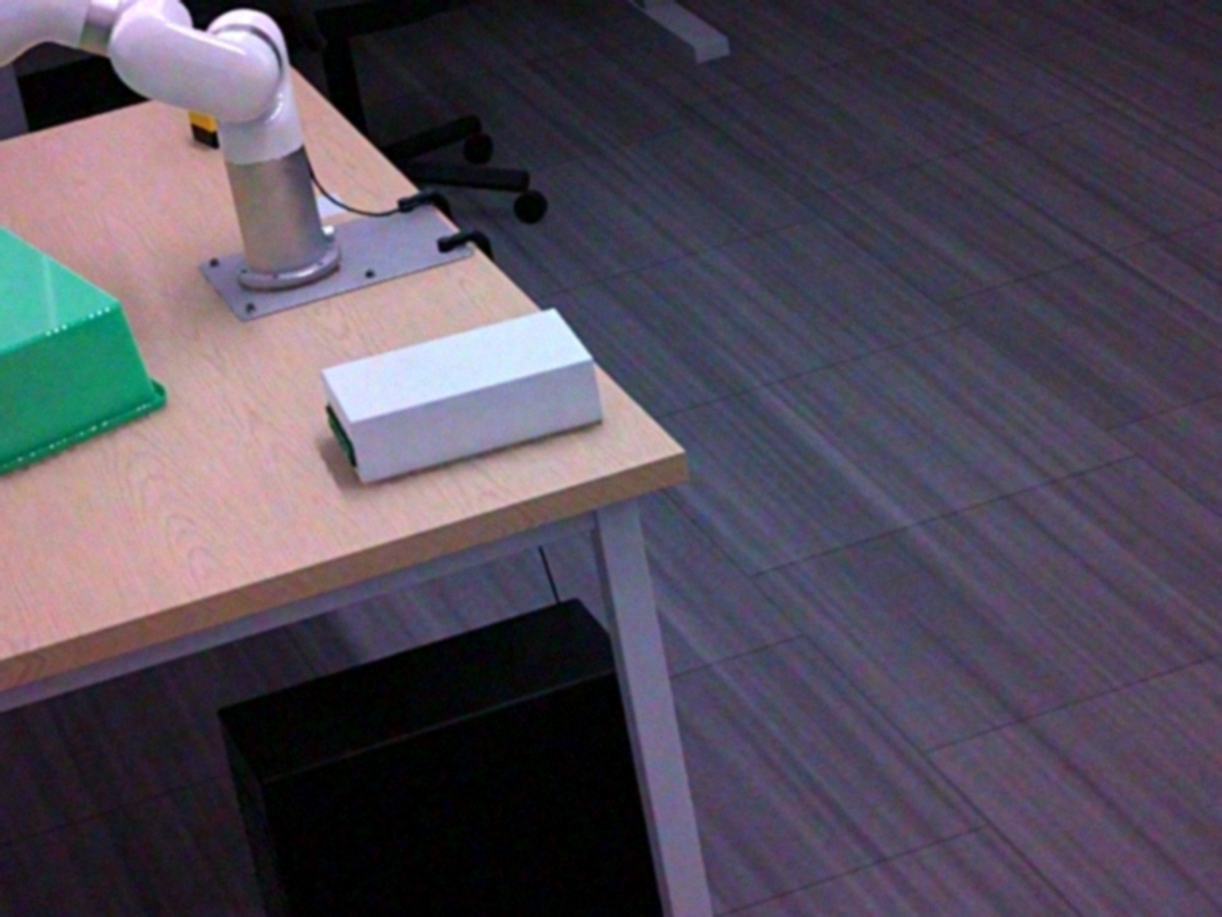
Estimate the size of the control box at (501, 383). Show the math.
True span ~ 28.5 cm
Edges: (332, 429), (593, 359)
Span in pixels = sqrt((593 - 332)**2 + (429 - 359)**2) = 270 px
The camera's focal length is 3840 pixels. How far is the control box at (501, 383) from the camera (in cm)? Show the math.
Depth = focal length * true span / span in pixels = 3840 * 28.5 / 270 = 405.3 cm
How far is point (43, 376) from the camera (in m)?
4.164
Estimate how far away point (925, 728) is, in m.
4.829
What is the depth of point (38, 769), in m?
5.143
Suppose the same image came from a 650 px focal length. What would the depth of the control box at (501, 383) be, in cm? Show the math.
Depth = focal length * true span / span in pixels = 650 * 28.5 / 270 = 68.6 cm
